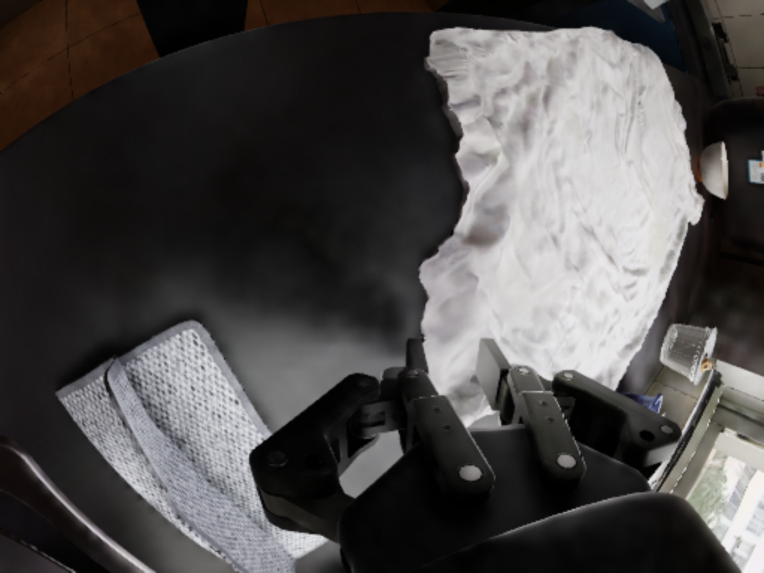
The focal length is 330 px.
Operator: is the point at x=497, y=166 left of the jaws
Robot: no
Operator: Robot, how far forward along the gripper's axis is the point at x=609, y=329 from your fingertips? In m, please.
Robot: 0.109 m
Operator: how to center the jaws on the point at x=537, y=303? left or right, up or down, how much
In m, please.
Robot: right by 0.073 m, up by 0.012 m
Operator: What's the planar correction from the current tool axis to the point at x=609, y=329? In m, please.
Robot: right by 0.193 m, down by 0.034 m
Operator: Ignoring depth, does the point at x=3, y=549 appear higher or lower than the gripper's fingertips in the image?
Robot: lower
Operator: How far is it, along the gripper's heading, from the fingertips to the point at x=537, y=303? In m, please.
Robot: 0.052 m
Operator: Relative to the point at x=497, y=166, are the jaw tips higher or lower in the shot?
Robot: lower
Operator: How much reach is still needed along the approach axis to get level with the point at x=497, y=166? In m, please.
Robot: 0.025 m
